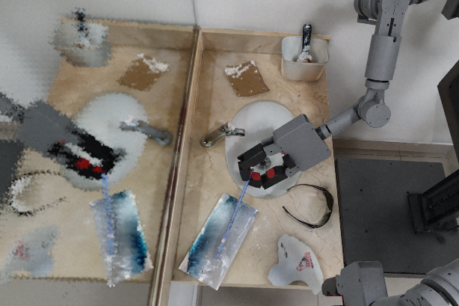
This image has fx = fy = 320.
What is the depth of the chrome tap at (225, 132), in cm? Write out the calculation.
Physical span ≈ 15.5 cm
Edges: (199, 141), (240, 128)
Span in the image = √((240 − 199)² + (141 − 128)²) = 43 px
Distance from the camera = focal length × physical span / span in the image = 320 × 15.5 / 43 = 115.3 cm
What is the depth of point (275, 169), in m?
1.054
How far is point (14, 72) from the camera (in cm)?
29.4
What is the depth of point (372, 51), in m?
0.820
